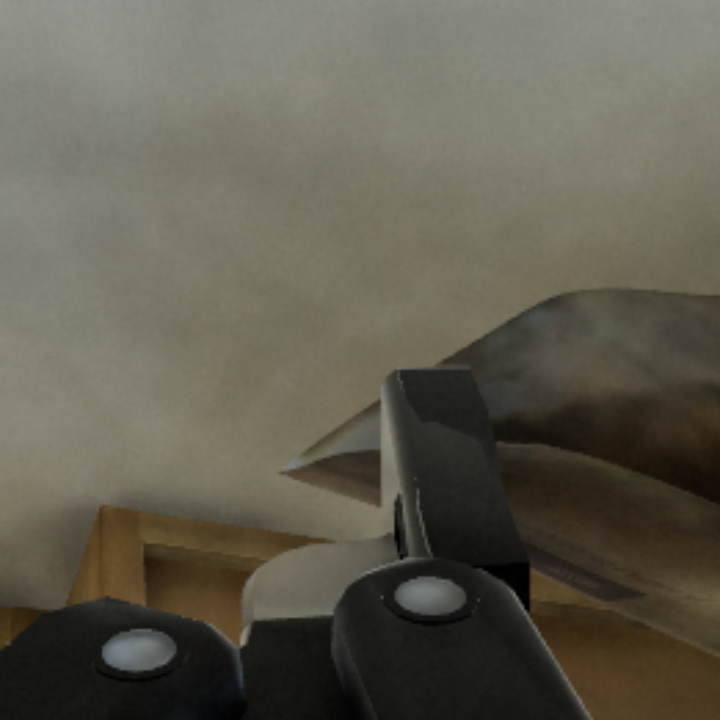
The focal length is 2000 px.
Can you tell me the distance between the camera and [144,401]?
0.335 m

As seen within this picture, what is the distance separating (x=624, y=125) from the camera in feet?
0.999

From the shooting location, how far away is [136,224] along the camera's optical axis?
1.010 feet

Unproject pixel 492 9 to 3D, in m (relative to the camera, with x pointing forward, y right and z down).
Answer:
(0.287, 0.019, -0.050)

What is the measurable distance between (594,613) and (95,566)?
0.308 feet

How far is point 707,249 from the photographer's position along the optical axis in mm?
324

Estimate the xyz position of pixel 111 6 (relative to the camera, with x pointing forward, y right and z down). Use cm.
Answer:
(27.9, -3.5, -5.0)

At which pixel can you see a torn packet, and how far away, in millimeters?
(671, 467), 179 millimeters

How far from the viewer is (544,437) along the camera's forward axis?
0.187 m

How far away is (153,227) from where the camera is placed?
0.309 m

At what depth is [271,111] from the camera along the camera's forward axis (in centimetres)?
29.5

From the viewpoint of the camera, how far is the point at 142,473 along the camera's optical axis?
0.347m

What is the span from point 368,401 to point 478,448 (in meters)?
0.190
